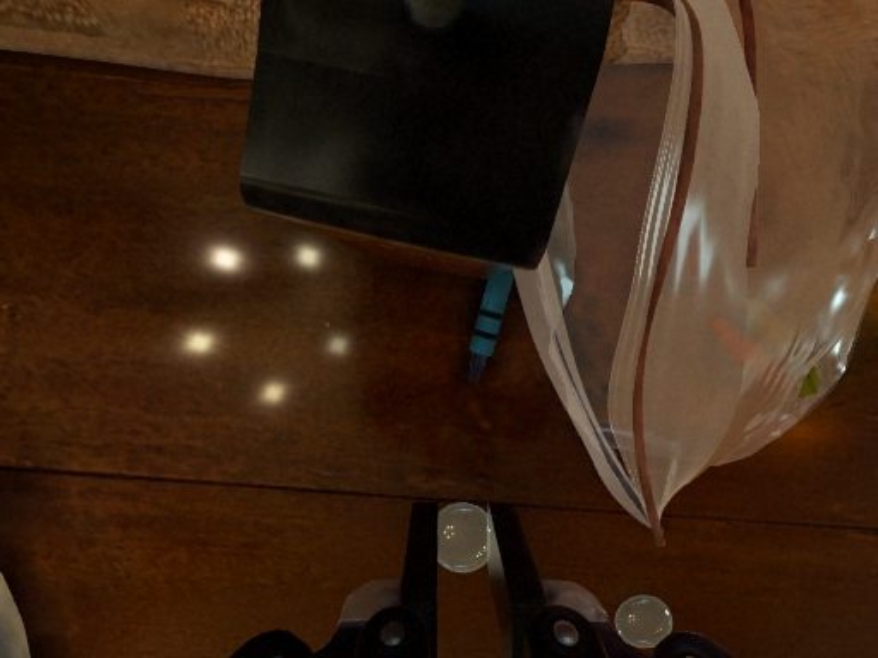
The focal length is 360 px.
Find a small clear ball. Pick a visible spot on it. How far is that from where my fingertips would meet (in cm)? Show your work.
Where the fingertips would meet: pixel (462, 532), depth ≈ 10.6 cm
Small clear ball: pixel (455, 540), depth ≈ 9.9 cm
Ahead = object depth − fingertip depth = 9.9 − 10.6 = -0.7 cm
Right of the fingertips ≈ -0.2 cm
Down from the fingertips ≈ -0.2 cm
Straight-line distance = √(ahead² + right² + down²) = √((-0.7)² + (-0.2)² + (-0.2)²) = 0.8 cm
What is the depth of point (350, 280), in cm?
12.4
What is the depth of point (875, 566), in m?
0.133
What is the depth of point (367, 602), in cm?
7.3
